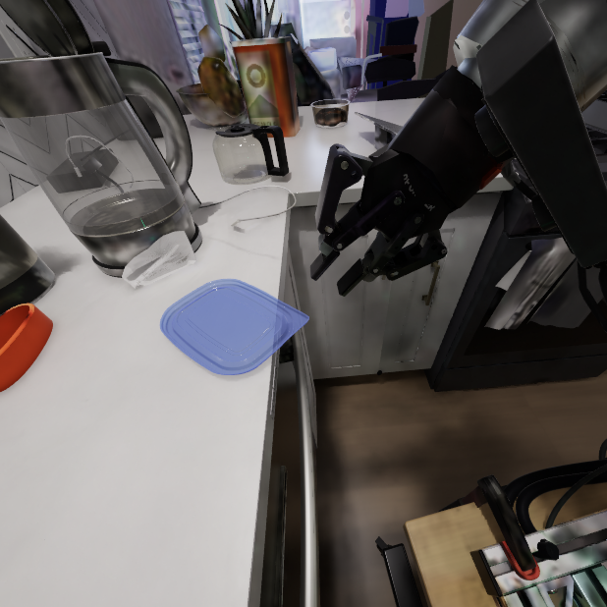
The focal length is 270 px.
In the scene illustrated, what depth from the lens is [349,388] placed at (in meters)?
1.233

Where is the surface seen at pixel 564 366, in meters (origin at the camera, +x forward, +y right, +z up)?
(0.995, 1.109, -0.271)

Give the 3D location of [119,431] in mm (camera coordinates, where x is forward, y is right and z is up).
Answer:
(255, -163, -119)

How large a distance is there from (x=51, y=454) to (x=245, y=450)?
0.169 m

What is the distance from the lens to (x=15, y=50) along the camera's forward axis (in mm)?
804

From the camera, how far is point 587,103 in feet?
0.504

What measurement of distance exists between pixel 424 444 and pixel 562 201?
113.4 centimetres

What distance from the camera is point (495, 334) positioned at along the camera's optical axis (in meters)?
0.857

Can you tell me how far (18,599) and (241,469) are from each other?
0.148 metres

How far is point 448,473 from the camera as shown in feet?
2.964

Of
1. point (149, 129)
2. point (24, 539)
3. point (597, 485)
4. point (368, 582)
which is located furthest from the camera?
point (149, 129)

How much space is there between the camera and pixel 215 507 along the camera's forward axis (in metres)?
0.196

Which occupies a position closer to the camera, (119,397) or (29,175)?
(119,397)

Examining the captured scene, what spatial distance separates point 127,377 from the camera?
301 mm

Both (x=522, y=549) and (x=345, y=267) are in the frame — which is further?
(x=345, y=267)

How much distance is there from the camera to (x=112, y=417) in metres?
0.267

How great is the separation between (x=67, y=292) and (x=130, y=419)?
269 mm
